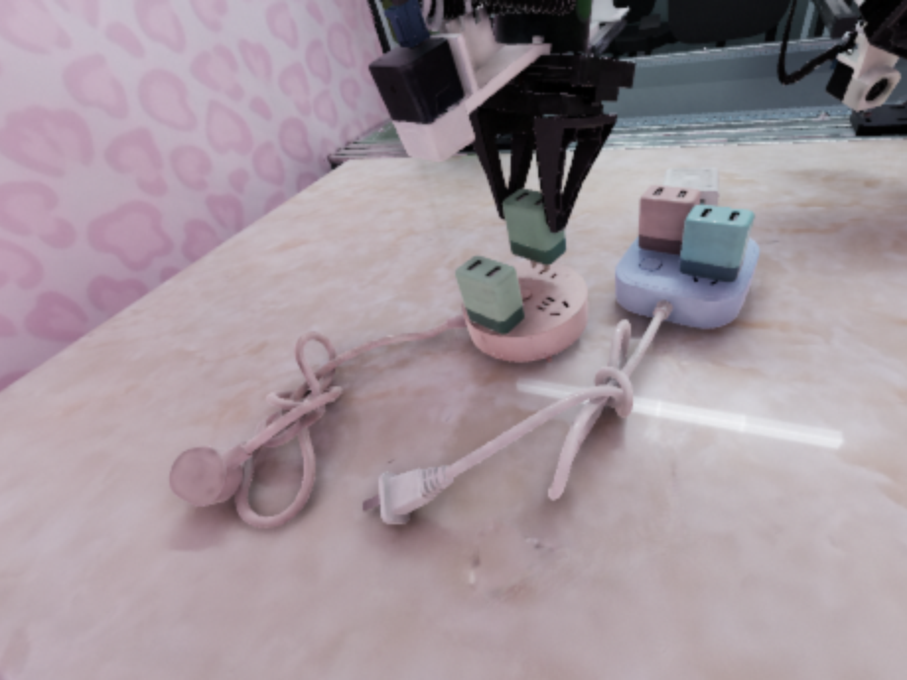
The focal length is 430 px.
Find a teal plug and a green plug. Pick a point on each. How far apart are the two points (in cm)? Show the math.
Teal plug: pixel (706, 241), depth ≈ 29.6 cm
Green plug: pixel (523, 223), depth ≈ 31.1 cm
Gap across the image ≈ 12.8 cm
Depth gap = 31.1 - 29.6 = 1.5 cm
Distance = √(gap across the image² + depth gap²) = √(12.8² + 1.5²) = 12.9 cm
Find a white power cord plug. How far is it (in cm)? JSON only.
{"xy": [411, 483], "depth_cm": 23.7}
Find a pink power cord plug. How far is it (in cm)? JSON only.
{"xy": [196, 483], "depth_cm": 26.0}
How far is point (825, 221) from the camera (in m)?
0.40
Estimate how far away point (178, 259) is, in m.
0.60
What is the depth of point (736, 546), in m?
0.21
